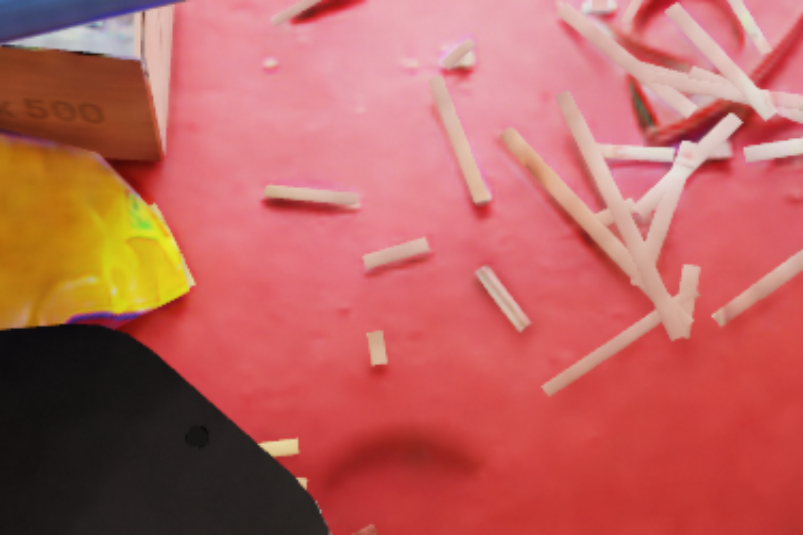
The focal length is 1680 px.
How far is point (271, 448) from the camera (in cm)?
115.8
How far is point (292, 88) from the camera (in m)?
1.245
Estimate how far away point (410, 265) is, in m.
1.185
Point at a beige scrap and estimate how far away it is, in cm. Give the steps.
Pixel: (501, 301)
Edge pixels: (481, 268), (525, 328)
Span in pixels = √((525 - 481)² + (328 - 268)²) = 74 px
Real span ≈ 5.2 cm
Distance = focal length × real span / span in pixels = 1680 × 5.2 / 74 = 118.1 cm
